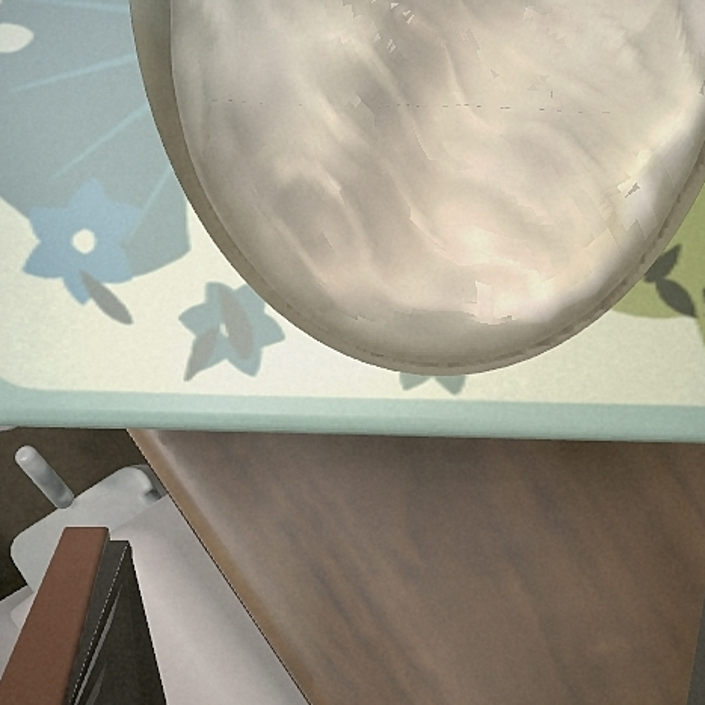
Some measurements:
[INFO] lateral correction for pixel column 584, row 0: Right
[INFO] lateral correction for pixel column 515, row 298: Right
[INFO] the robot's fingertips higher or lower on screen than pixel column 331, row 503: Lower
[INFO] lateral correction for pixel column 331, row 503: Left
